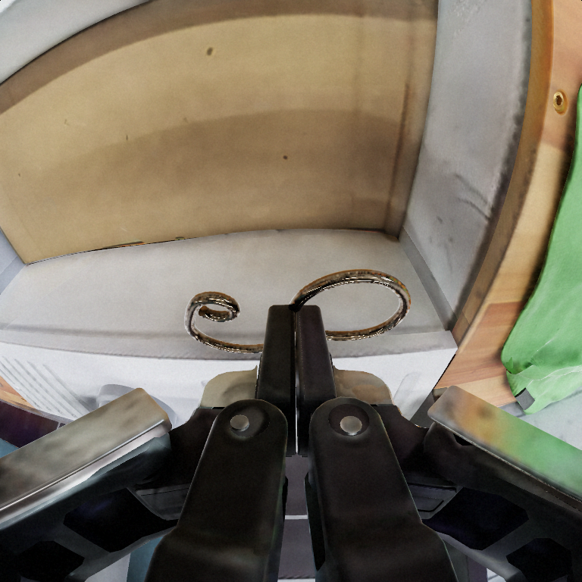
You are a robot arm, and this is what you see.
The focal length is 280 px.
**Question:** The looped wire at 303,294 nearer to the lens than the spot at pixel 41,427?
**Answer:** yes

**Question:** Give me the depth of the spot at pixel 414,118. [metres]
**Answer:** 0.117 metres

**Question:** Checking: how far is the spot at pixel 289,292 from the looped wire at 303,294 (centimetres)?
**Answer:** 7.0 centimetres

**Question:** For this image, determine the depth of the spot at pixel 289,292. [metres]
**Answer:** 0.139 metres

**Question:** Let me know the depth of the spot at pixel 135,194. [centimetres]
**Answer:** 15.4 centimetres

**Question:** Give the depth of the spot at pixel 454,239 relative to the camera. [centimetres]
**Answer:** 10.6 centimetres

